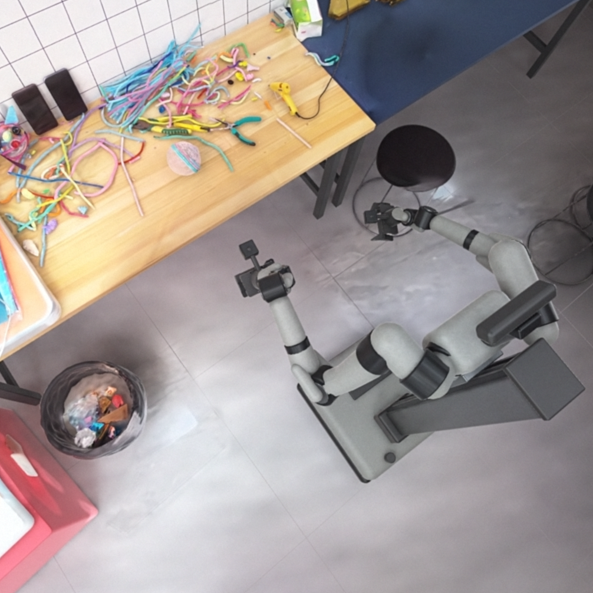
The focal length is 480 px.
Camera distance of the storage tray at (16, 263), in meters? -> ~1.35 m
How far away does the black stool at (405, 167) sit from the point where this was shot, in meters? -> ~1.96 m
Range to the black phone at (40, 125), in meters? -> ~1.52 m
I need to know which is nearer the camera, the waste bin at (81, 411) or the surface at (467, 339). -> The surface at (467, 339)
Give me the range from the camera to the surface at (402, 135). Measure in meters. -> ~2.02 m
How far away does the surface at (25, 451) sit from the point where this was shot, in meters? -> ~1.73 m
